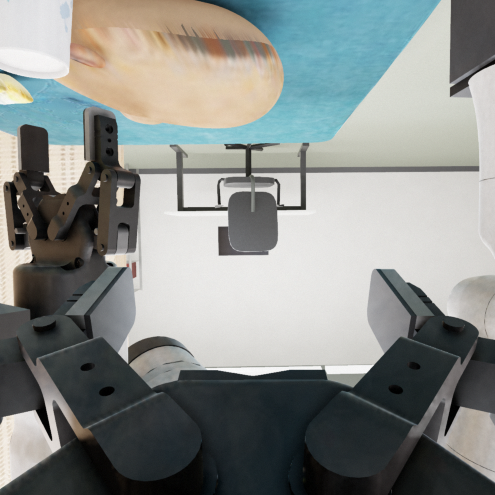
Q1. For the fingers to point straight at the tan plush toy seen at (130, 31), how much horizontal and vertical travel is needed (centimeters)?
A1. 9.7 left, then 12.0 up

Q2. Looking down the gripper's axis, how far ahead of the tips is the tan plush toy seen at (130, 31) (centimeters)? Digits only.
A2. 23.0

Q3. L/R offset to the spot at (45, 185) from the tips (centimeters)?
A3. 17.9 left

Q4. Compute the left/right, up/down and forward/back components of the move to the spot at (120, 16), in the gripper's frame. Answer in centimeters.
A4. 10.6 left, then 13.1 up, then 23.7 forward

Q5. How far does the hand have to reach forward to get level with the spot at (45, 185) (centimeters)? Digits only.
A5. 21.5

